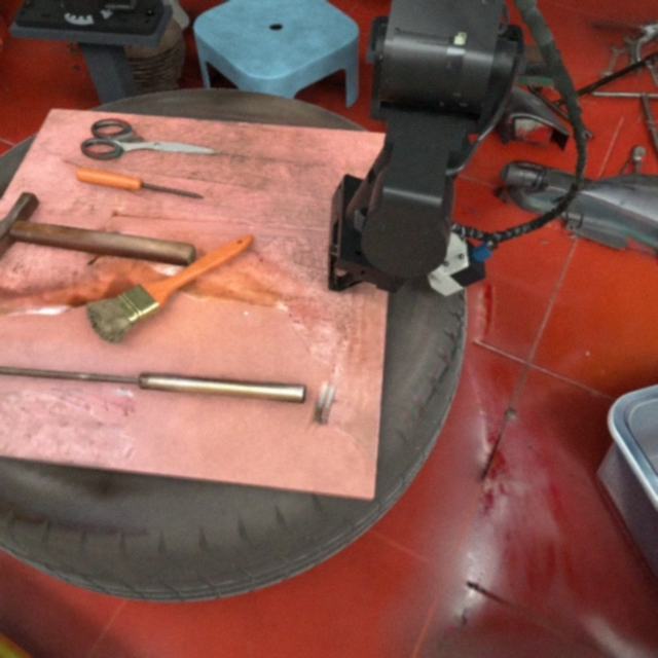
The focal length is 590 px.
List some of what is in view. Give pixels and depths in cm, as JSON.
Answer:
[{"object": "orange handled paint brush", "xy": [121, 307], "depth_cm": 55.3}, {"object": "orange screwdriver", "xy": [106, 178], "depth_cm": 65.0}, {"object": "hammer", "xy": [78, 240], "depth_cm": 59.9}]

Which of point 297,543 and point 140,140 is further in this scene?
point 140,140

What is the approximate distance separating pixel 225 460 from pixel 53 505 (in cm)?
14.2

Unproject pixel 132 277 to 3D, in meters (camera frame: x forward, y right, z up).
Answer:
(0.596, -0.199, 0.052)

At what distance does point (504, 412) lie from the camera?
76.1 centimetres

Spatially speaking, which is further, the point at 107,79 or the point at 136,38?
the point at 107,79

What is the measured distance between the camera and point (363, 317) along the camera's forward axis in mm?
569

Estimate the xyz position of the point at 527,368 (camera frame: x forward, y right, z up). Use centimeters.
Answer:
(79.6, 26.9, -5.3)

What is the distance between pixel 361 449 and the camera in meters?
0.499

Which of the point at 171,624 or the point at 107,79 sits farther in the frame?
the point at 107,79

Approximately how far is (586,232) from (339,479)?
640mm

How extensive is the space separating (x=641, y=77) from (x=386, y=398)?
39.03 inches

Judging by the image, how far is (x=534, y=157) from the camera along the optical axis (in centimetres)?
102.0

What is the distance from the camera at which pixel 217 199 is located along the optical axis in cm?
65.2

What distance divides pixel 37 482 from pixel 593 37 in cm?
129.7

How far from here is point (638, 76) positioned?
1146 mm

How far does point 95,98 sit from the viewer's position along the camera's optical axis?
1101 mm

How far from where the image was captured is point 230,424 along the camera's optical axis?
511 millimetres
